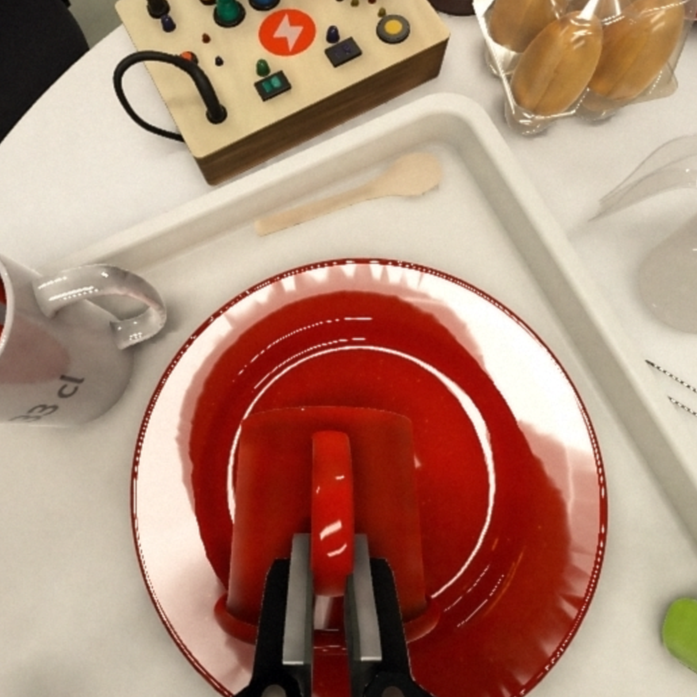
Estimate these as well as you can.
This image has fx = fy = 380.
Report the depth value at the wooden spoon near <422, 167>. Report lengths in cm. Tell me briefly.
Approximately 27.3 centimeters.
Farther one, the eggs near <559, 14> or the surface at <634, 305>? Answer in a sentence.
The surface at <634, 305>, it's more distant.
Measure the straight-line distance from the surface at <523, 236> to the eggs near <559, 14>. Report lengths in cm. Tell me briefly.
About 11.4 centimeters.
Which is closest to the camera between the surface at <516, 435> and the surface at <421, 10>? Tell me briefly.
The surface at <516, 435>, it seems.
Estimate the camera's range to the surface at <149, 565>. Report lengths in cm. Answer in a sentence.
The camera is 18.9 centimeters from the surface at <149, 565>.
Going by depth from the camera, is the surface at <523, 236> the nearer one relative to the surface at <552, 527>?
no
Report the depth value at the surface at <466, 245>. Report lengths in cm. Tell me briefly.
Roughly 26.3 centimeters.
